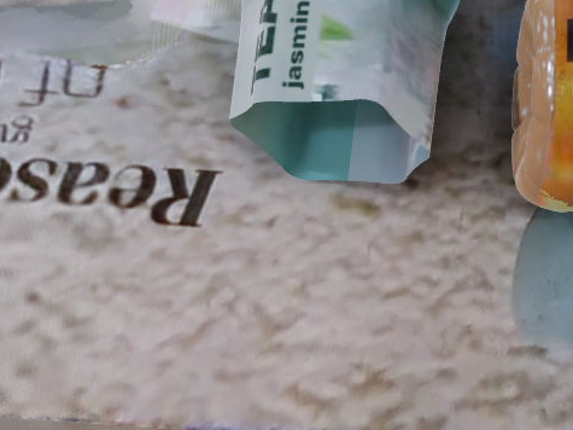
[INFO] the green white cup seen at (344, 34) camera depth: 1.24 m
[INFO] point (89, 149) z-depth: 1.29 m
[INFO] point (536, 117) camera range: 1.22 m
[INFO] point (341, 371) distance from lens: 1.25 m
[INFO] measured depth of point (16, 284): 1.27 m
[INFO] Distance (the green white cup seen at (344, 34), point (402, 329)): 0.09 m
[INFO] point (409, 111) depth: 1.24 m
